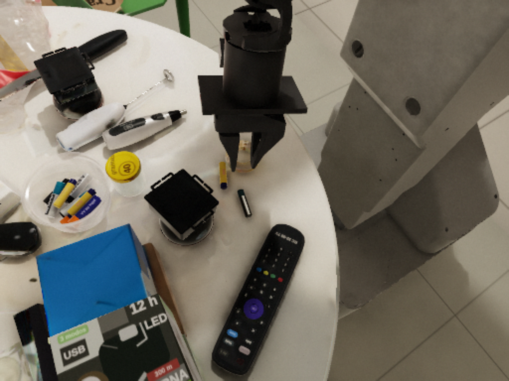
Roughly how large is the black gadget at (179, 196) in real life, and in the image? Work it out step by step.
Physical size ≈ 9.5 cm
Edges: (167, 173), (202, 240)
Size in pixels = sqrt((202 - 167)^2 + (240 - 173)^2) = 76 px
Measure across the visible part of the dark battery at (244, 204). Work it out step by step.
Physical size ≈ 4.2 cm
Edges: (239, 189), (249, 218)
Size in pixels = sqrt((249 - 239)^2 + (218 - 189)^2) = 31 px
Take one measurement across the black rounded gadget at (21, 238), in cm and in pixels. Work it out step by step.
Physical size ≈ 4.4 cm
Edges: (21, 221), (21, 256)
Size in pixels = 256 - 221 = 35 px
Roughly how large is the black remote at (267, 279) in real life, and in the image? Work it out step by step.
Physical size ≈ 18.6 cm
Edges: (226, 370), (292, 227)
Size in pixels = sqrt((292 - 226)^2 + (370 - 227)^2) = 157 px
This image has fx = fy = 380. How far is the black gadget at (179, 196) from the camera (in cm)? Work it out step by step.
Depth = focal length * physical size / size in pixels = 380 * 9.5 / 76 = 47.5 cm
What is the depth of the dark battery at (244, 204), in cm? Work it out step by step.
Depth = focal length * physical size / size in pixels = 380 * 4.2 / 31 = 51.5 cm
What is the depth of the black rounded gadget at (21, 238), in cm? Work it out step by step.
Depth = focal length * physical size / size in pixels = 380 * 4.4 / 35 = 47.8 cm
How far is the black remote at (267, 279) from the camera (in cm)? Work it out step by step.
Depth = focal length * physical size / size in pixels = 380 * 18.6 / 157 = 45.0 cm
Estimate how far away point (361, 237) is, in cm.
103.1
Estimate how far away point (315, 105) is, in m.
1.539
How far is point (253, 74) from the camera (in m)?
0.341
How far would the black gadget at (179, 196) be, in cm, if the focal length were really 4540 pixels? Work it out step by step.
Depth = focal length * physical size / size in pixels = 4540 * 9.5 / 76 = 567.5 cm
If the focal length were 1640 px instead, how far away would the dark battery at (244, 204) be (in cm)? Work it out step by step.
Depth = focal length * physical size / size in pixels = 1640 * 4.2 / 31 = 222.2 cm
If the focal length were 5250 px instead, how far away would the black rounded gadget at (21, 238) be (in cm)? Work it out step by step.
Depth = focal length * physical size / size in pixels = 5250 * 4.4 / 35 = 660.0 cm
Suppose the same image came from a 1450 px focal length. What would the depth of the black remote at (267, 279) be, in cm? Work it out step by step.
Depth = focal length * physical size / size in pixels = 1450 * 18.6 / 157 = 171.8 cm
